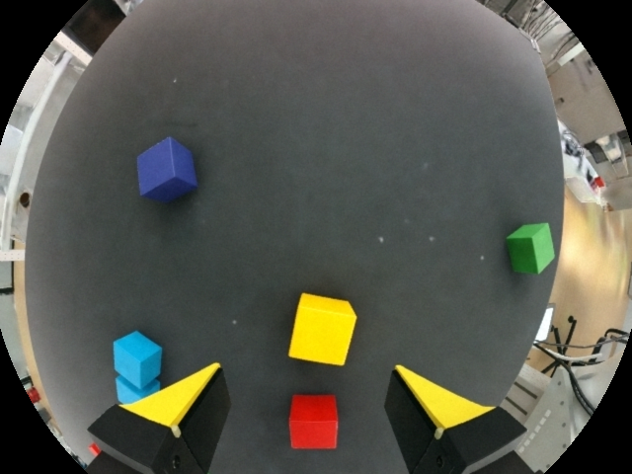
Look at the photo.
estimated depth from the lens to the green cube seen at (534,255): 109 mm
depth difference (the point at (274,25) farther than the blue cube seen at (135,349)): 28 mm
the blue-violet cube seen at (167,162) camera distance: 111 mm
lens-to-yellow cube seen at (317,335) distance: 108 mm
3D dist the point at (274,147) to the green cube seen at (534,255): 203 mm
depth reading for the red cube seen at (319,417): 111 mm
